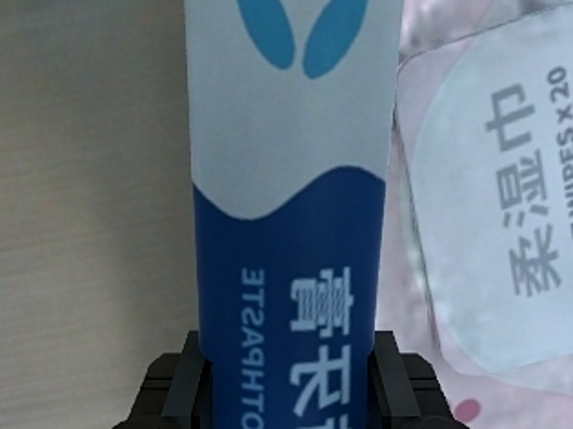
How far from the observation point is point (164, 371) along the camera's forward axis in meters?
0.15

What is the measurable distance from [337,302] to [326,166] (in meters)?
0.03

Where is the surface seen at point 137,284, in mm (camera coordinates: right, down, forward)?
(-43, 20, 219)

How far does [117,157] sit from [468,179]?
95mm

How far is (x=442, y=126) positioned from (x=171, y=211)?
0.08 meters

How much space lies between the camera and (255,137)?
0.455 ft

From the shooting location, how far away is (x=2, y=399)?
22.8 cm

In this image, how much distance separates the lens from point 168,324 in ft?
0.73

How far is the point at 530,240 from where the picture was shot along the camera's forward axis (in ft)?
0.65

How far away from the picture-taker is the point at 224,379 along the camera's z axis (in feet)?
0.48

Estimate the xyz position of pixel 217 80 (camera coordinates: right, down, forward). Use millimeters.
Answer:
(-13, -25, 140)

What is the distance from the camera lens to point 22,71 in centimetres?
20.2

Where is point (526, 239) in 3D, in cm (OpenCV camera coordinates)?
(6.3, 0.6, 19.9)

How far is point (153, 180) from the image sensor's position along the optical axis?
0.690ft

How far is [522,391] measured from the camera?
0.21 m

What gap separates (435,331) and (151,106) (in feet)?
0.32

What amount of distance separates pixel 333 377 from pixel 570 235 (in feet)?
0.29

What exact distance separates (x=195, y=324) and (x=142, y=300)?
17mm
